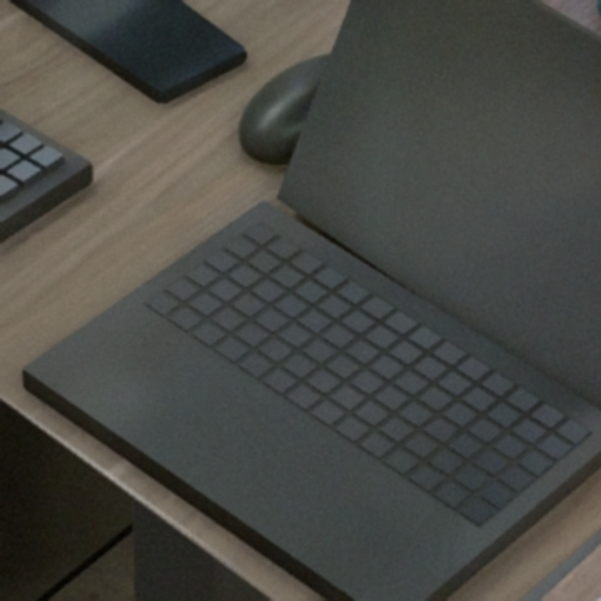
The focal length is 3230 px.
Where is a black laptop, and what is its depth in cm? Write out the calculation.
Location: (363, 431)
Edges: (234, 535), (588, 28)
Size in the image = sqrt((588 - 234)^2 + (535 - 28)^2) = 618 px
Physical size ≈ 38.9 cm
Depth = focal length * physical size / size in the image = 3230 * 38.9 / 618 = 203.3 cm
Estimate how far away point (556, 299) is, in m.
2.018
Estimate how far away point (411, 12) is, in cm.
207.3
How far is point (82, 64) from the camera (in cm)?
221.2
